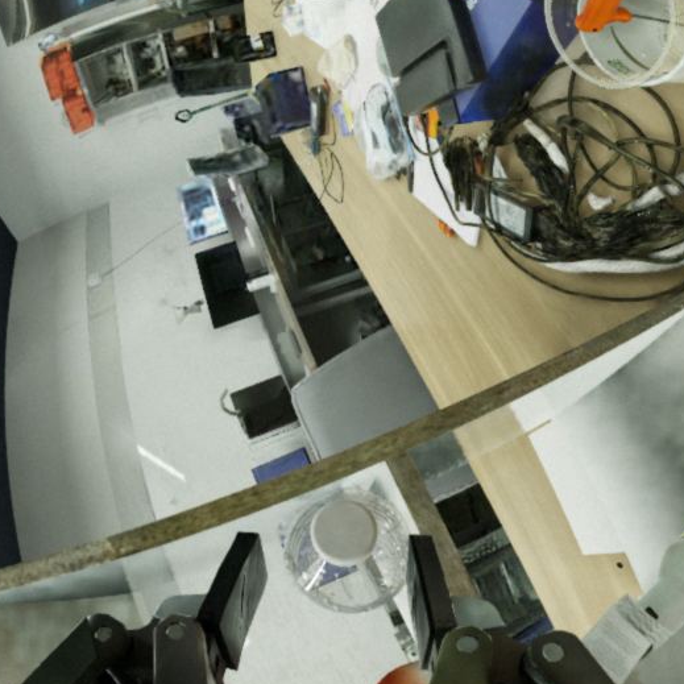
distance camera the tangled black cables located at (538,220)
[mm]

Approx. 426 mm.

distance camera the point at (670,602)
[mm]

Approx. 172 mm.

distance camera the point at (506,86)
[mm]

Approx. 352 mm.

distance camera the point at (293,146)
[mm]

Approx. 1407 mm.

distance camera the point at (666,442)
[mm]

Approx. 329 mm.

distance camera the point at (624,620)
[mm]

Approx. 136 mm.

